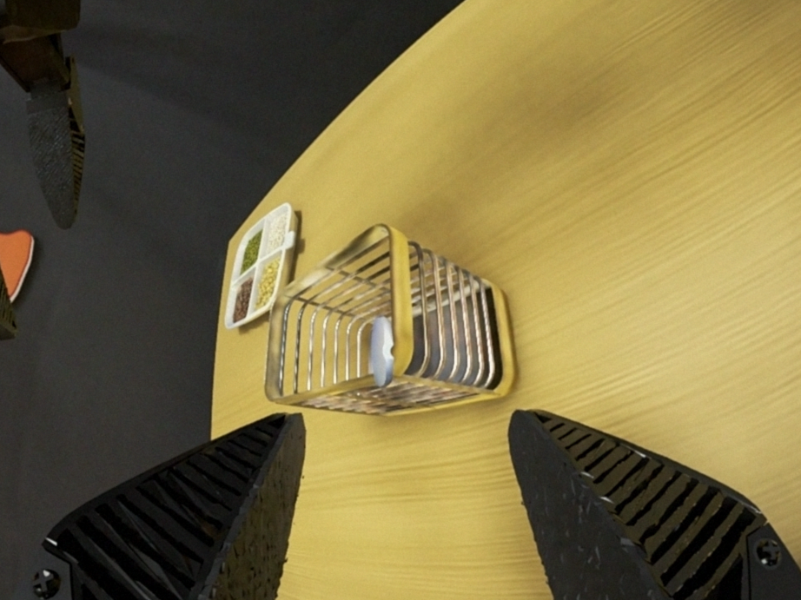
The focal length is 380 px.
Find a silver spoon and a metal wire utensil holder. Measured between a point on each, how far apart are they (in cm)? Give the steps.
Silver spoon: at (380, 371), depth ≈ 9.1 cm
Metal wire utensil holder: at (469, 368), depth ≈ 17.6 cm
Offset across the image ≈ 4.5 cm
Depth offset = 17.6 − 9.1 = 8.5 cm
Distance = √(offset across the image² + depth offset²) = √(4.5² + 8.5²) = 9.6 cm
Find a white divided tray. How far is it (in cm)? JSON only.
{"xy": [274, 254], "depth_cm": 47.1}
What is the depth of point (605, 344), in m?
0.18
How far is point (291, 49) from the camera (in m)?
0.84
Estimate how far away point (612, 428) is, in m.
0.16
